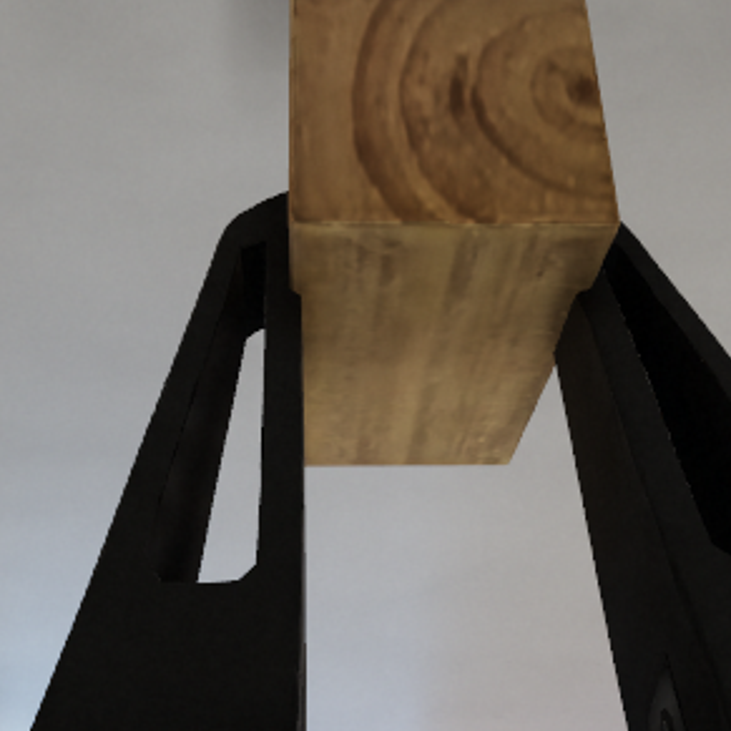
Distance of the spot at pixel (237, 496) from camera < 20cm?
No.
Estimate the distance from the camera to the wooden building block located at (491, 192). (in centimeters) Reply in plain English.
Maybe 9.9cm.
What's the camera's distance to the spot at pixel (636, 302), in centimeters? Reply in plain English.
Estimated at 11.3cm.
Tell me which of the spot at pixel (31, 501) and the spot at pixel (513, 579) is more distant from the lens. Reply in plain English.
The spot at pixel (513, 579), I'd say.
